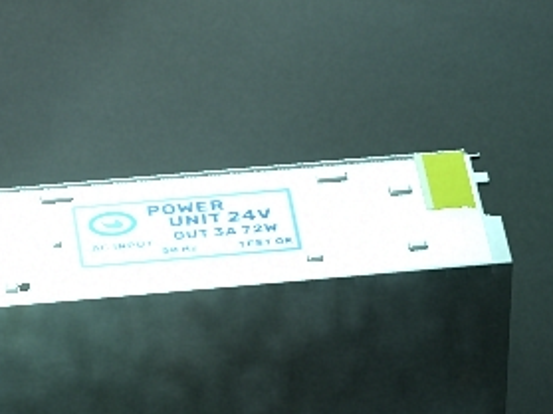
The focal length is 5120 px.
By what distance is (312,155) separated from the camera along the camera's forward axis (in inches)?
51.81

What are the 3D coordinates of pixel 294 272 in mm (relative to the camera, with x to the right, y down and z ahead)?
(4, 14, 1131)

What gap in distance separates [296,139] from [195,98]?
0.031 m

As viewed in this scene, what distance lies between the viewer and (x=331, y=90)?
1336 millimetres

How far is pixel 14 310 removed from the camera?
1124 millimetres

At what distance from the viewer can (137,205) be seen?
114.8 cm

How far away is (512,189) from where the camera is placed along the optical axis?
1.306m

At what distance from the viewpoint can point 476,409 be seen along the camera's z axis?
116.3 cm

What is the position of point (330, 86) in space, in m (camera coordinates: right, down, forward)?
(0.014, -0.032, 1.337)

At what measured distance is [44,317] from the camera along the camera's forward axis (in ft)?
3.696

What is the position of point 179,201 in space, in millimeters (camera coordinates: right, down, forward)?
(-22, -1, 1149)

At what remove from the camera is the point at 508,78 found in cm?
134.0

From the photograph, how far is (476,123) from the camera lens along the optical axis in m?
1.326

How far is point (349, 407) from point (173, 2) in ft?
0.767
